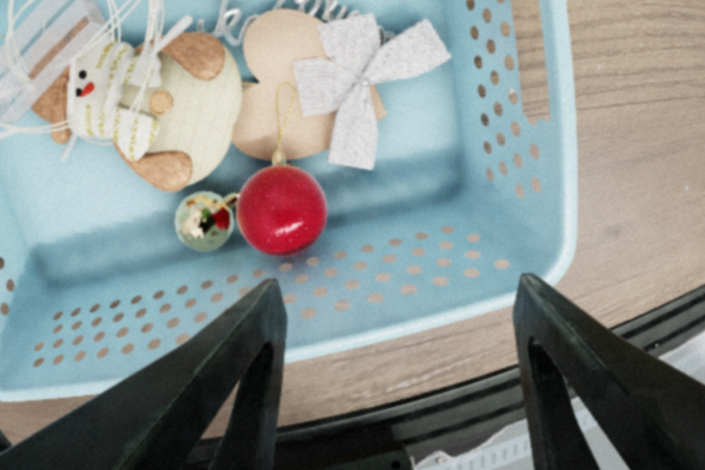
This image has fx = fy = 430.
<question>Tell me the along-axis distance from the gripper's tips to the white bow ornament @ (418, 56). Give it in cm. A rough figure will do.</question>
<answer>About 13 cm</answer>
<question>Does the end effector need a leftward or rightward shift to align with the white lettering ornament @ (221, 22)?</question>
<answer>Left</answer>
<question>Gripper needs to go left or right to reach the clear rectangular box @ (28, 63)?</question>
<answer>Left</answer>
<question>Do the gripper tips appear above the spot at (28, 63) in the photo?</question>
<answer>Nope</answer>
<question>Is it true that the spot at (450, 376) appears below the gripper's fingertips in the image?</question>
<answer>Yep</answer>
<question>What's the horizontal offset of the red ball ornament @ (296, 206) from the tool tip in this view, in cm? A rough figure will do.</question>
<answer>Left: 4 cm</answer>
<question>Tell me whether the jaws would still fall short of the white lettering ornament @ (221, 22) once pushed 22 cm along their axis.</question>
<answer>Nope</answer>
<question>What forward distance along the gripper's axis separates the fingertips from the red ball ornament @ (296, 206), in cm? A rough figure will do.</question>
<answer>About 8 cm</answer>
